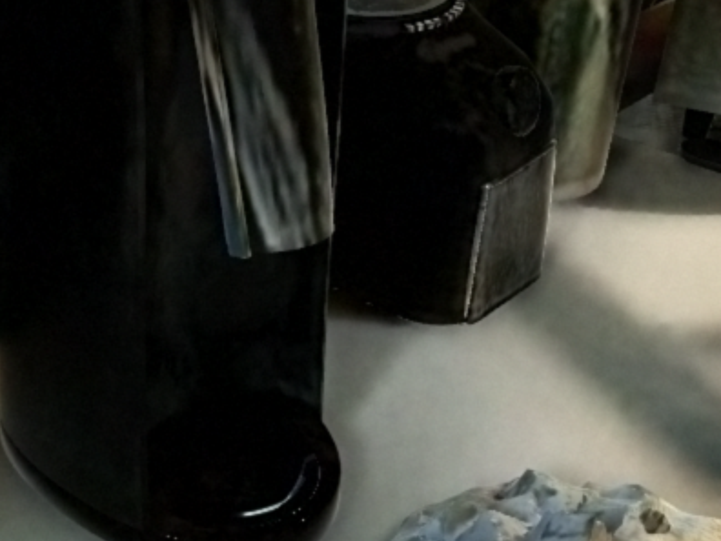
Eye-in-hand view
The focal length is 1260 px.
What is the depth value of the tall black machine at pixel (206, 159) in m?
0.540 m
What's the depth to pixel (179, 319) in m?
0.571 m
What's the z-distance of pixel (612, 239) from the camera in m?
0.845 m
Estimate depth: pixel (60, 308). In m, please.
0.501 m
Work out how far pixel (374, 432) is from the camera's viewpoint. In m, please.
0.643 m
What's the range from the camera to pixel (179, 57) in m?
0.507 m
